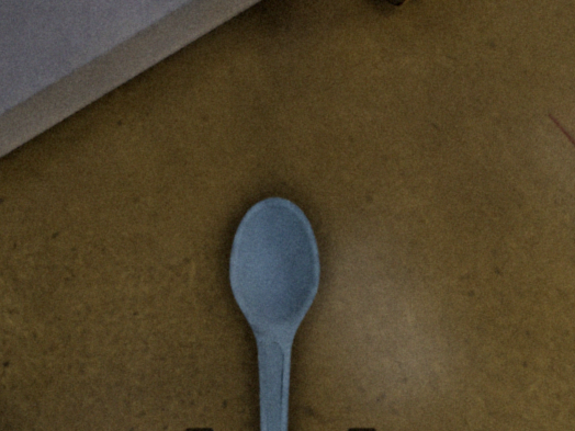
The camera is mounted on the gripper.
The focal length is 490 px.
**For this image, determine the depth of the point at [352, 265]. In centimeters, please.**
20.1 cm.

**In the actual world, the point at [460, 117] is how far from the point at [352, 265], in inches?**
2.9 in.

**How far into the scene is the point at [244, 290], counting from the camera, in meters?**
0.194 m.

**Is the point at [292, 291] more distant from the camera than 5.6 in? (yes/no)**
Yes.

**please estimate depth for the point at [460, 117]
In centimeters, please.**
19.7 cm.

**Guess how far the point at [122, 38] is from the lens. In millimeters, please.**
145 mm.

